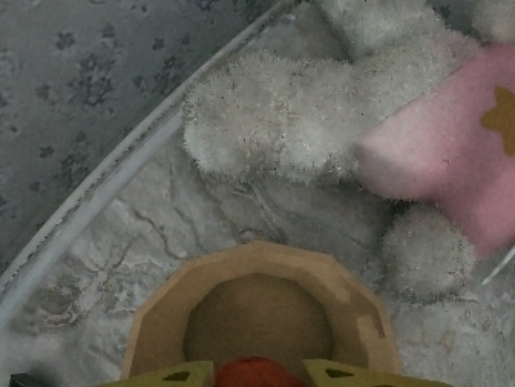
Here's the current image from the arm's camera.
The left-right offset of the teddy bear at x=488, y=163 with respect to the end effector is 0.12 metres right.
In the end effector frame, the vertical misalignment between the approach axis and the teddy bear at x=488, y=163 is 0.04 metres up.
Ignoring sideways offset, the teddy bear at x=488, y=163 is ahead of the fingertips along the gripper's axis by 0.07 metres.
